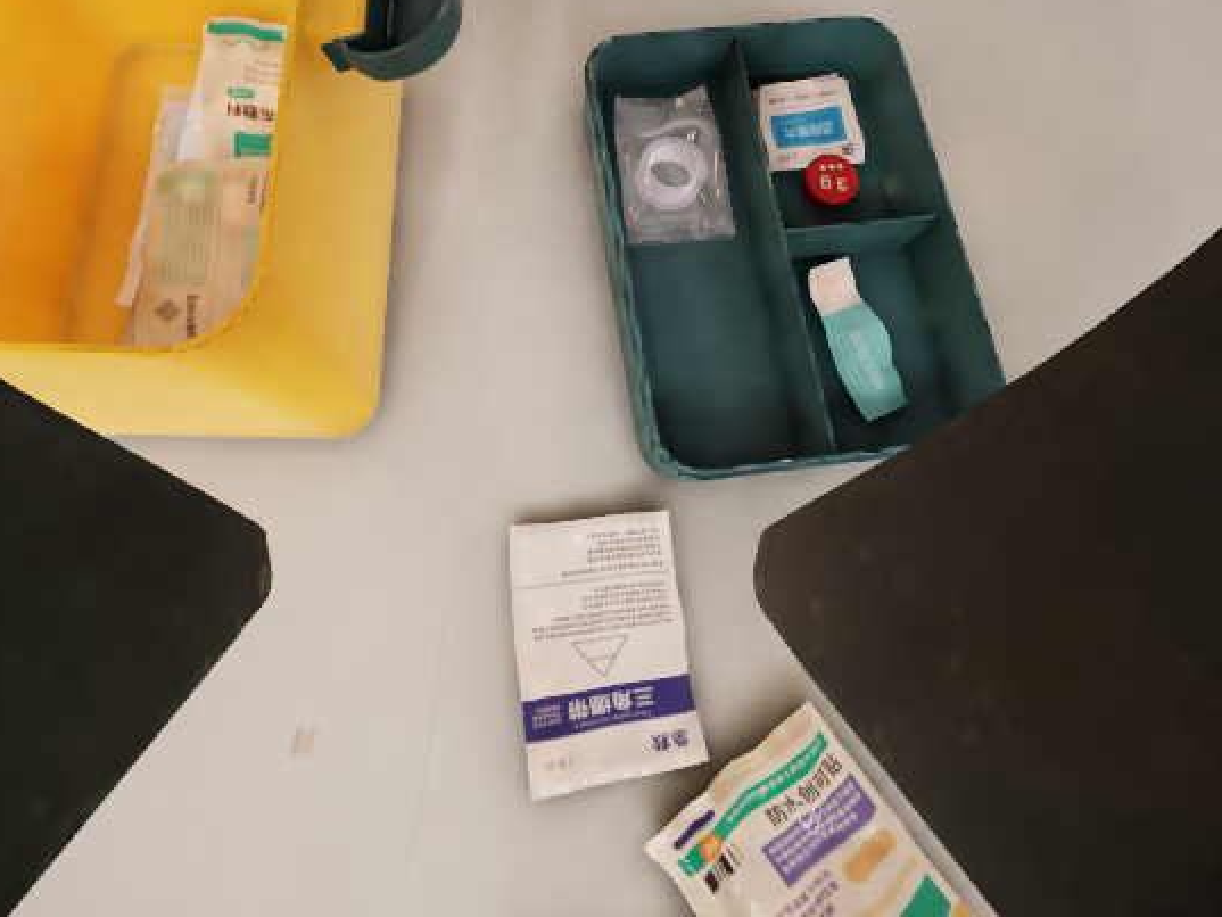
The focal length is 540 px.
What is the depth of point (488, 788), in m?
0.22
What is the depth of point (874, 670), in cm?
6.4
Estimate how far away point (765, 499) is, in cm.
24.6
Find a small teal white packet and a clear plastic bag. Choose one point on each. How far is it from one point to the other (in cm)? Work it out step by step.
Small teal white packet: pixel (865, 337), depth ≈ 25.1 cm
Clear plastic bag: pixel (697, 196), depth ≈ 25.9 cm
Gap across the image ≈ 10.2 cm
Depth gap = 25.9 − 25.1 = 0.8 cm
Total distance = √(gap across the image² + depth gap²) = √(10.2² + 0.8²) = 10.2 cm
